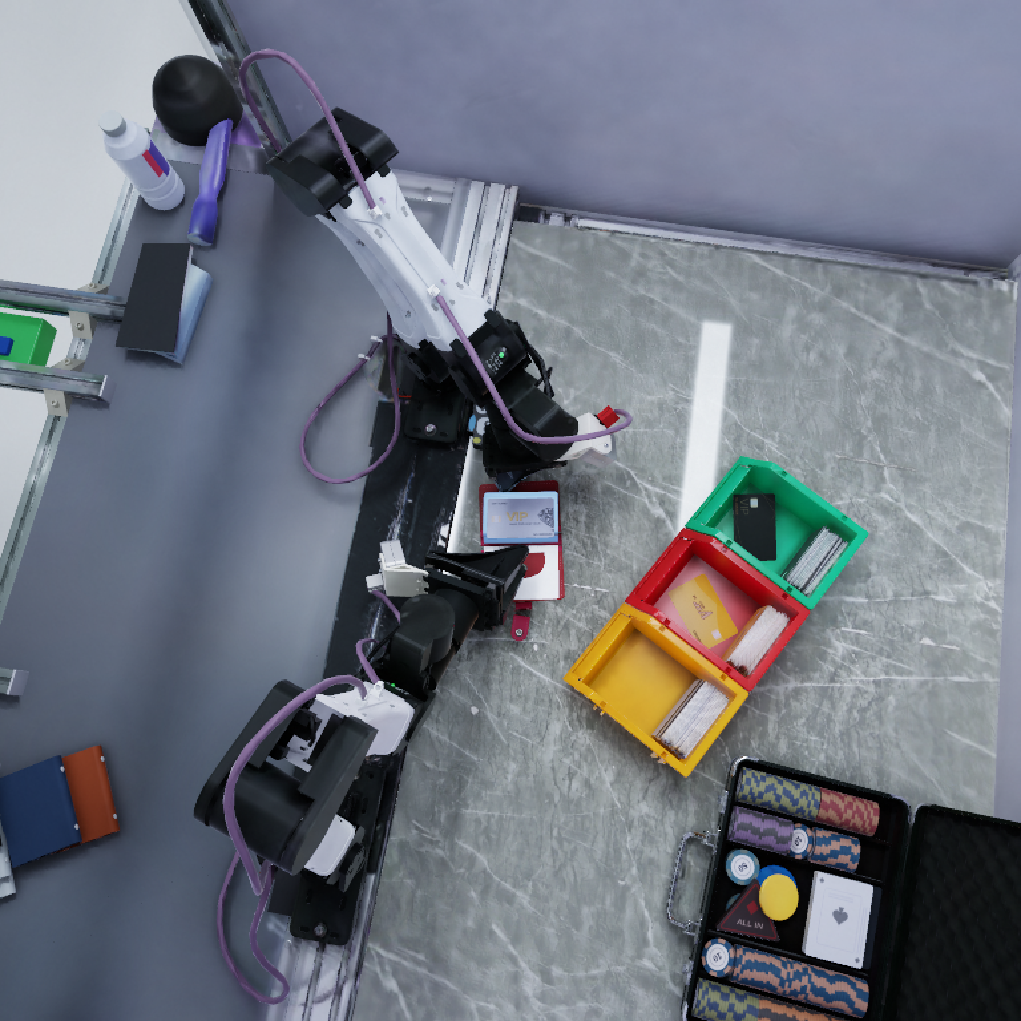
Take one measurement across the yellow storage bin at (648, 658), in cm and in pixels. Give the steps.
Physical size ≈ 18.6 cm
Edges: (593, 639), (716, 737)
Size in the image = √((716 − 593)² + (737 − 639)²) = 157 px
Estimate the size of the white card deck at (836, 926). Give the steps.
Physical size ≈ 9.0 cm
Edges: (831, 960), (844, 877)
Size in the image = √((844 − 831)² + (960 − 877)²) = 84 px
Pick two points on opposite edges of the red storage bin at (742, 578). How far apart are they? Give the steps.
Physical size ≈ 18.6 cm
Edges: (656, 560), (780, 652)
Size in the image = √((780 − 656)² + (652 − 560)²) = 154 px
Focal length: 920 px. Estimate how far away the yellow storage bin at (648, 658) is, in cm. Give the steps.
Distance from the camera = focal length × physical size ÷ size in the image = 920 × 18.6 ÷ 157 = 109.0 cm
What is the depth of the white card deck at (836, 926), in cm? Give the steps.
Distance from the camera = focal length × physical size ÷ size in the image = 920 × 9.0 ÷ 84 = 98.6 cm
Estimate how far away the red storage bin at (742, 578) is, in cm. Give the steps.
Distance from the camera = focal length × physical size ÷ size in the image = 920 × 18.6 ÷ 154 = 111.1 cm
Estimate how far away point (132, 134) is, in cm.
117.6
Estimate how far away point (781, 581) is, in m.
1.084
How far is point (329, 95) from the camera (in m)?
1.183
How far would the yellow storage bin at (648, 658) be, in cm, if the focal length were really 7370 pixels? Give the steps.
Distance from the camera = focal length × physical size ÷ size in the image = 7370 × 18.6 ÷ 157 = 873.1 cm
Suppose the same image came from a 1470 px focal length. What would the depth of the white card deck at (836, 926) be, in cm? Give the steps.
Distance from the camera = focal length × physical size ÷ size in the image = 1470 × 9.0 ÷ 84 = 157.5 cm
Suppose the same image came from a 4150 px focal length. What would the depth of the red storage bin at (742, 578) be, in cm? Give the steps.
Distance from the camera = focal length × physical size ÷ size in the image = 4150 × 18.6 ÷ 154 = 501.2 cm
